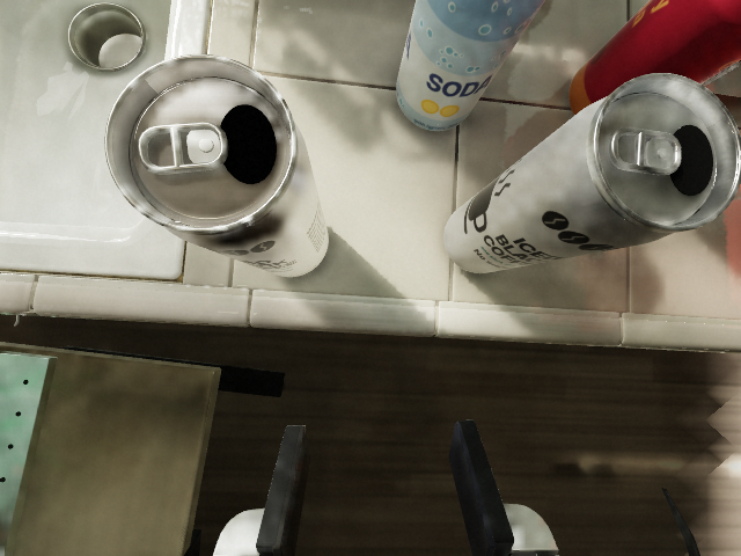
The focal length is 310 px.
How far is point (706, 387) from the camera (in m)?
1.25
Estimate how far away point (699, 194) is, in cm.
10.8
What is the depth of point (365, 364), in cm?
114.7
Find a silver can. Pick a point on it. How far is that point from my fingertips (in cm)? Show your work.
Where the fingertips would meet: pixel (383, 432), depth ≈ 12.2 cm
Silver can: pixel (673, 163), depth ≈ 10.5 cm
Forward = object depth − fingertip depth = 10.5 − 12.2 = -1.7 cm
Right of the fingertips ≈ 9.7 cm
Down from the fingertips ≈ -9.9 cm
Straight-line distance = √(forward² + right² + down²) = √((-1.7)² + 9.7² + (-9.9)²) = 14.0 cm
